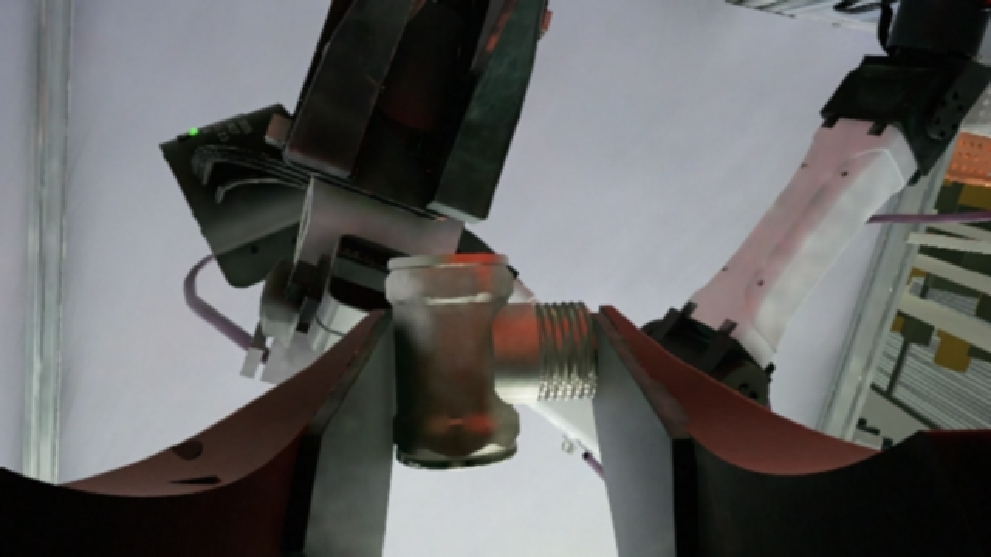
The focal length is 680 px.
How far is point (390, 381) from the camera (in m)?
0.14
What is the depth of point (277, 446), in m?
0.08
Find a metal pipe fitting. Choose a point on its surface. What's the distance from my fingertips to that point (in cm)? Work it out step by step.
Where the fingertips would meet: at (491, 304), depth ~ 14.3 cm
Metal pipe fitting: at (505, 359), depth ~ 13.4 cm
Ahead = object depth - fingertip depth = 13.4 - 14.3 = -0.9 cm
Right of the fingertips ~ 0.3 cm
Down from the fingertips ~ 1.0 cm
Distance = sqrt(ahead**2 + right**2 + down**2) = sqrt((-0.9)**2 + 0.3**2 + 1.0**2) = 1.4 cm
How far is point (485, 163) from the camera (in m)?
0.23
